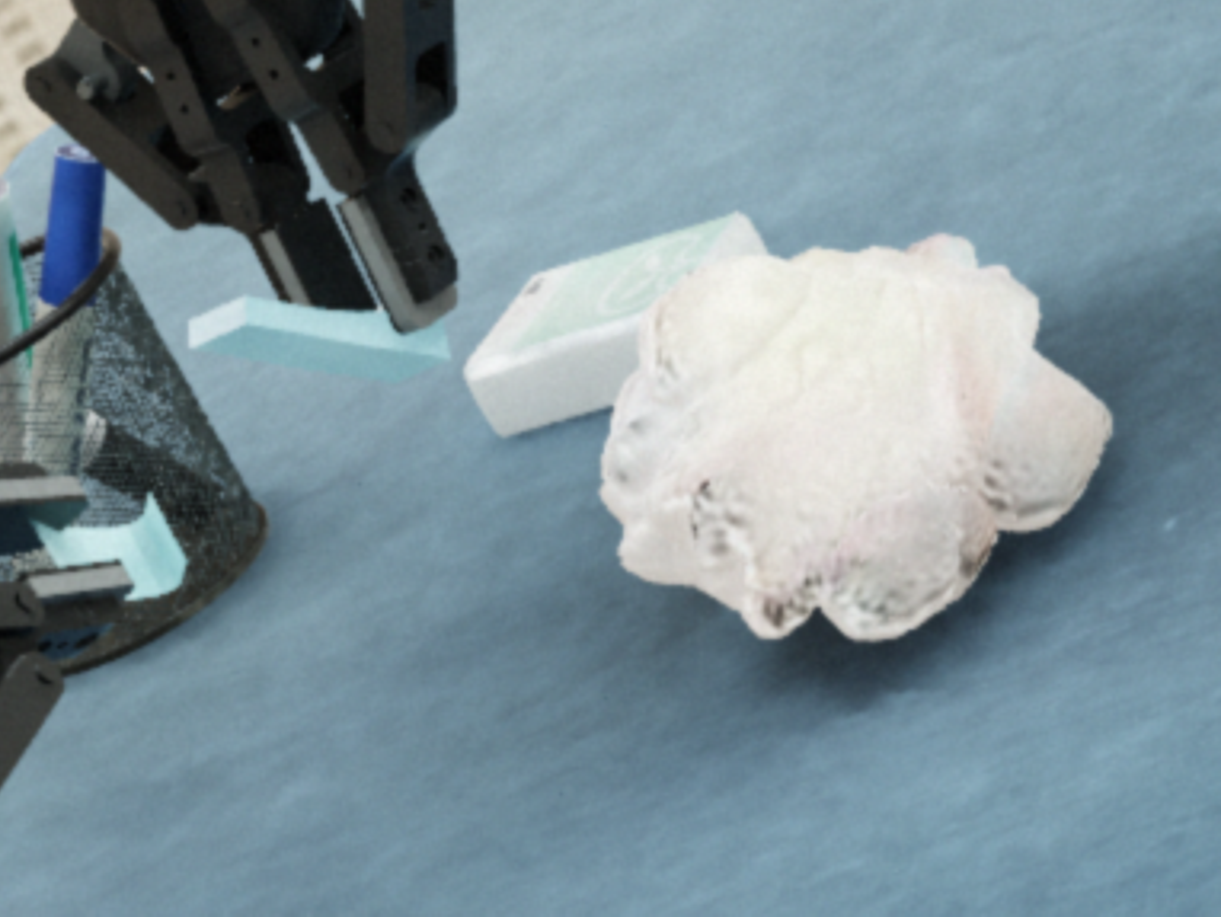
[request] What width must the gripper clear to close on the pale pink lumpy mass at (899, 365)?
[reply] 0.12 m
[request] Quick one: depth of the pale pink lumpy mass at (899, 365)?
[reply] 1.69 m
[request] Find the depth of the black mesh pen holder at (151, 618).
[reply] 1.97 m
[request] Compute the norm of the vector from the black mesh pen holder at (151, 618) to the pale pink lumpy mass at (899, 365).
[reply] 0.34 m
